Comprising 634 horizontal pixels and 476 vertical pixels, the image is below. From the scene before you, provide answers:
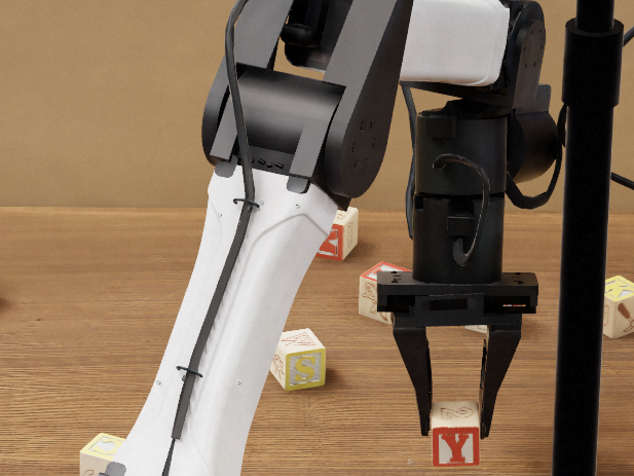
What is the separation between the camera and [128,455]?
2338mm

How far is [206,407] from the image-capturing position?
2333mm

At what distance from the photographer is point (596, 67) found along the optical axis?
2171 mm

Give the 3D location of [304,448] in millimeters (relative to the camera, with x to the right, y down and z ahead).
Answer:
(-8, 140, 2765)

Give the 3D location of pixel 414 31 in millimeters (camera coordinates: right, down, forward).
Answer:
(58, -122, 2460)

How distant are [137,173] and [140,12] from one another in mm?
128

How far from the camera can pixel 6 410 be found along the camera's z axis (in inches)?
110.29

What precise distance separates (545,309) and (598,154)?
761mm

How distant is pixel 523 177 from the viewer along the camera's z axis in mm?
2680

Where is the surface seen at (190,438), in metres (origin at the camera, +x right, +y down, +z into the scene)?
(-0.071, 0.112, 2.328)

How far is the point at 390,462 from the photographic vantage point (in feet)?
9.027

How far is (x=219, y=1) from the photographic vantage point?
9.889ft

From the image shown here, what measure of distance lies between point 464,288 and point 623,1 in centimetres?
48.2

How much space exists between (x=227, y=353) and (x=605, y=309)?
2.051 feet

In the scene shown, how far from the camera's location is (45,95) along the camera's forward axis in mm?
3042

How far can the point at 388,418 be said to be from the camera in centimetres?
280.4

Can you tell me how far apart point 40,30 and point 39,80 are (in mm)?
40
